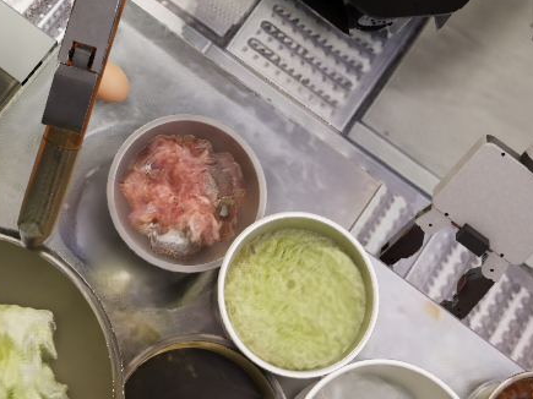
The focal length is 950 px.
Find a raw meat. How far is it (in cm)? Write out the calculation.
Pixel: (184, 201)
Edges: (120, 180), (237, 210)
Apparent size = √((237 − 120)² + (210 − 180)²) = 121 px
Actual size ≈ 13.3 cm
Distance from the camera = focal length × actual size ÷ apparent size = 950 × 13.3 ÷ 121 = 104.4 cm
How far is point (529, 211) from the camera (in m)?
1.312
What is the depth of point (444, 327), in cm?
103.4
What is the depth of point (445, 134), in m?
1.936
